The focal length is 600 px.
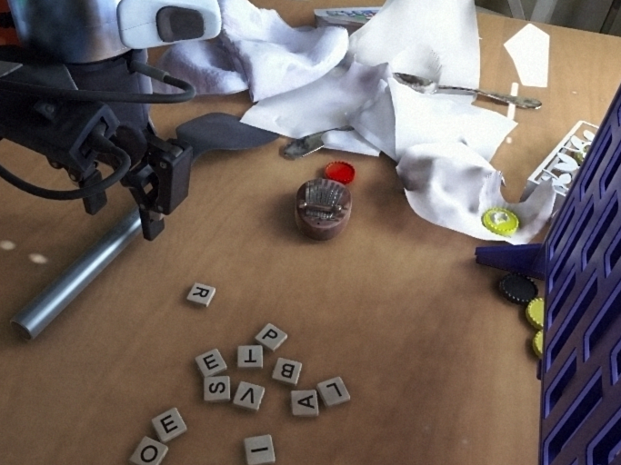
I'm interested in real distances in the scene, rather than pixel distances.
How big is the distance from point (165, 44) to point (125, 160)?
11.1cm

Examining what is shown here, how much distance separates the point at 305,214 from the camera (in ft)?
1.77

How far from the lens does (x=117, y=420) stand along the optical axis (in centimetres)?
41.1

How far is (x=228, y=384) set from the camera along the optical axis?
0.43m

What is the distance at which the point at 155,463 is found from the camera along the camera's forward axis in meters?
0.39

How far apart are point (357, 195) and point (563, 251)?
210 mm

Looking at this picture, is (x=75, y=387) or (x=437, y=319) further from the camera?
(x=437, y=319)

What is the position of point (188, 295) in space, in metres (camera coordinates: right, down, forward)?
(-0.100, 0.051, 0.485)

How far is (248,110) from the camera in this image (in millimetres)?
669

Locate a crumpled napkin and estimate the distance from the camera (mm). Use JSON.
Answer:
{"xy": [460, 187], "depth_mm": 570}

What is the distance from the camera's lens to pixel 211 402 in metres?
0.42

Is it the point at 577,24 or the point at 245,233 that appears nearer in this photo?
the point at 245,233

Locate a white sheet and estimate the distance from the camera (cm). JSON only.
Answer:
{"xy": [413, 123], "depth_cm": 63.1}

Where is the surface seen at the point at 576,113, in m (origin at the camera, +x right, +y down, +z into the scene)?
(0.315, -0.141, 0.720)

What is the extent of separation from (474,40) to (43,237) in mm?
530

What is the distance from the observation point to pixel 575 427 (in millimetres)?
351

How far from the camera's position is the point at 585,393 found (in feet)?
1.06

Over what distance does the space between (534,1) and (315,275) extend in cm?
133.3

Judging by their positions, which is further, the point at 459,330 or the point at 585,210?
the point at 459,330
